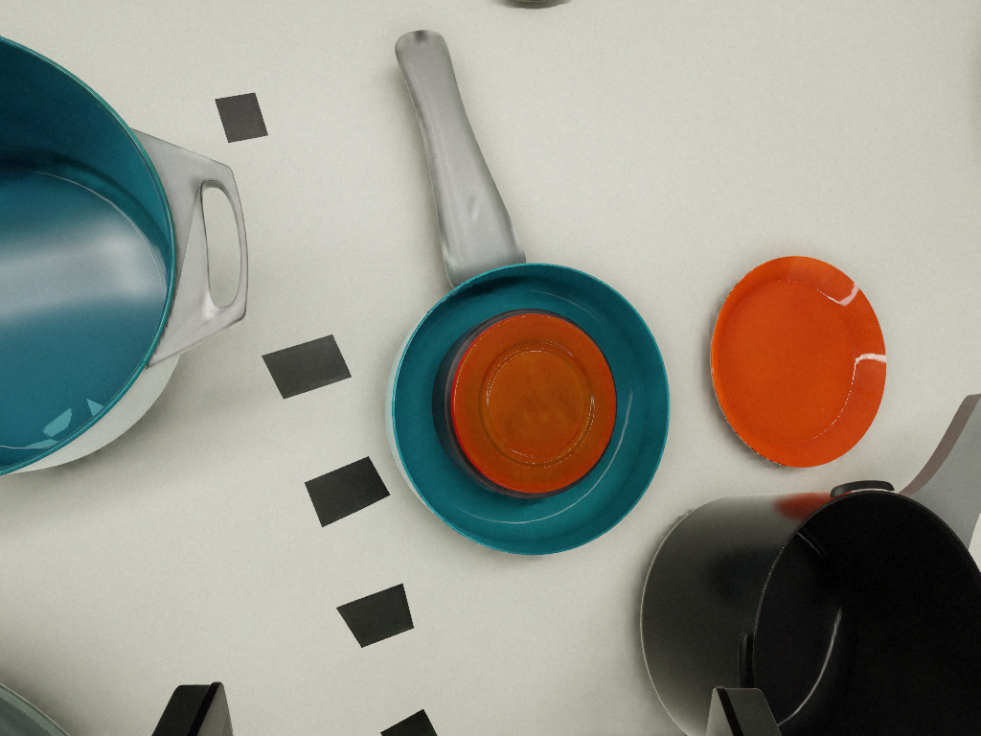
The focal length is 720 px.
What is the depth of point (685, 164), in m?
0.334
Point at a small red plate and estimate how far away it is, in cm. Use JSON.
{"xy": [814, 376], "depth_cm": 34.9}
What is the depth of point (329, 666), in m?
0.271
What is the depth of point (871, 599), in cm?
31.8
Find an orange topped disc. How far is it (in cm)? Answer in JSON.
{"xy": [552, 420], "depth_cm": 27.7}
